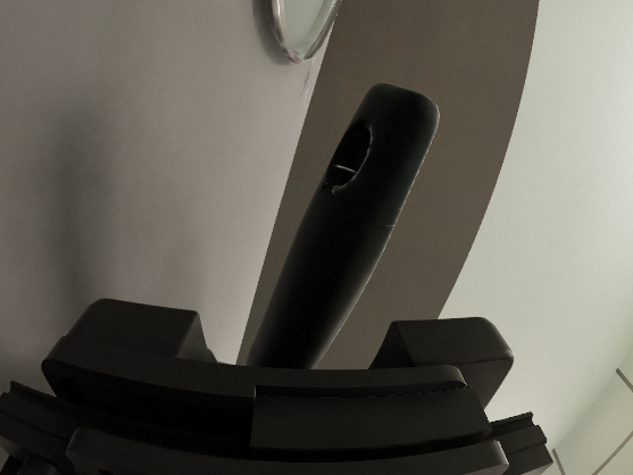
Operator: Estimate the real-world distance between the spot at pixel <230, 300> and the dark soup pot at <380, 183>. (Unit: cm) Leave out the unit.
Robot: 29.4
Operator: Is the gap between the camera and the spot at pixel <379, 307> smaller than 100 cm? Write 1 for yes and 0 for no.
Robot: 1
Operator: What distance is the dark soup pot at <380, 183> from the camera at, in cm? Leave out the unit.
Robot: 6.9
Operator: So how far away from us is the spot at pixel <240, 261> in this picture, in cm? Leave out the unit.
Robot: 32.2
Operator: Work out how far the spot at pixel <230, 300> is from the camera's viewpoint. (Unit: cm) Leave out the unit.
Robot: 33.4
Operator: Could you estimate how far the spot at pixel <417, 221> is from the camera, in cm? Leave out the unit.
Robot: 74.7
